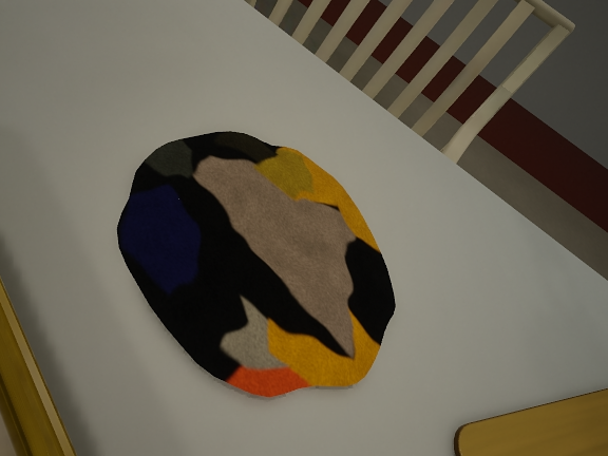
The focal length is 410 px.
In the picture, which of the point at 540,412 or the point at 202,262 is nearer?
the point at 202,262

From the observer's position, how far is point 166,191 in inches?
9.03

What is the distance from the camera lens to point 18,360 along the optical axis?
0.08 metres

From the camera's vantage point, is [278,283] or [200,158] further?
[200,158]

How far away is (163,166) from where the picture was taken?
9.53 inches

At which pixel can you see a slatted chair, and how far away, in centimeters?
[550, 44], 70.8 centimeters

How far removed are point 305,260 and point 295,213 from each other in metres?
0.04

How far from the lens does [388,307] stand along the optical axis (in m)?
0.26

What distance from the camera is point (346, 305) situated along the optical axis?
0.24 meters

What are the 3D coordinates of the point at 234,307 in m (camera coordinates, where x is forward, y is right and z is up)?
(0.209, -0.036, -0.041)

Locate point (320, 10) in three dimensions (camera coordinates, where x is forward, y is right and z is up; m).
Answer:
(0.803, 0.030, 0.421)

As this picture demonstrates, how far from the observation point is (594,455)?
26.4 cm

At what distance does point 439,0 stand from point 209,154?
2.128ft

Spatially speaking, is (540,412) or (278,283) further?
(540,412)

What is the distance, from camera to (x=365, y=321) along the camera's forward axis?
24.6 cm

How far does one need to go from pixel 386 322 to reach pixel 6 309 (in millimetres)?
209

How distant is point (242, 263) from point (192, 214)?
0.130 feet

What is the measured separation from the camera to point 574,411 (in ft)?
0.91
